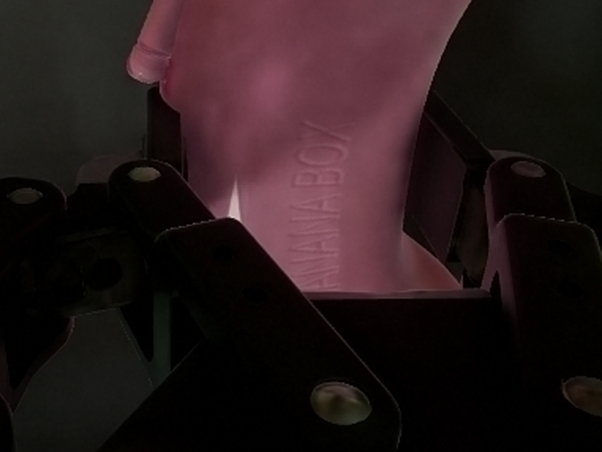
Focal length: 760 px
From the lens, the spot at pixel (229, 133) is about 14.0 centimeters away.
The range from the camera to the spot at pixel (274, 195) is 14.5 centimeters.
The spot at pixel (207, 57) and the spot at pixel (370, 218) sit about 4.6 centimeters from each other.
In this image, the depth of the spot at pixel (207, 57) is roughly 13.6 centimeters.
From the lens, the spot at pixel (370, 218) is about 15.4 centimeters away.
